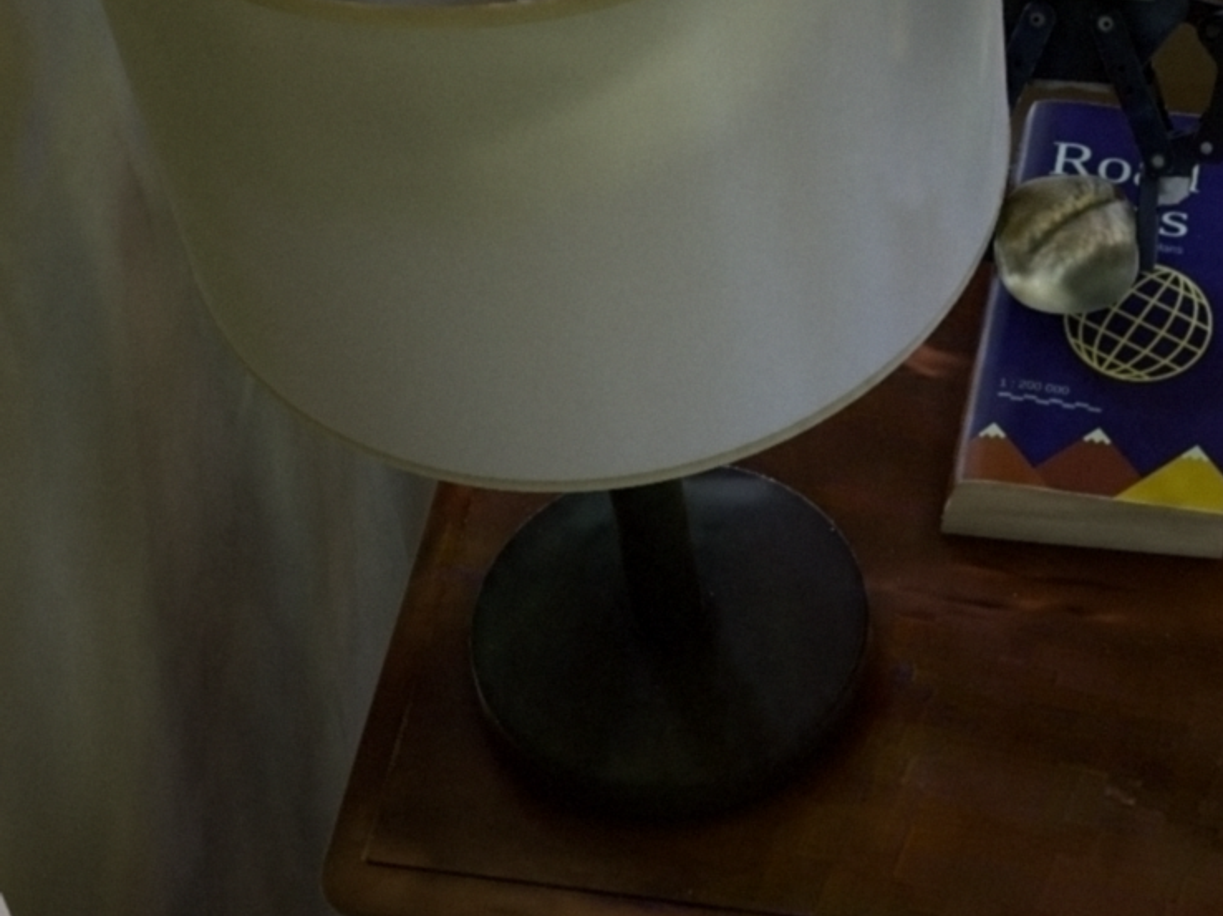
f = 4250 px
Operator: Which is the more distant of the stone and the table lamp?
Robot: The stone.
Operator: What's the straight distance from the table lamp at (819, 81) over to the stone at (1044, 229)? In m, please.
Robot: 0.42 meters.
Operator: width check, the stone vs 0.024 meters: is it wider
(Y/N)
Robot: Y.
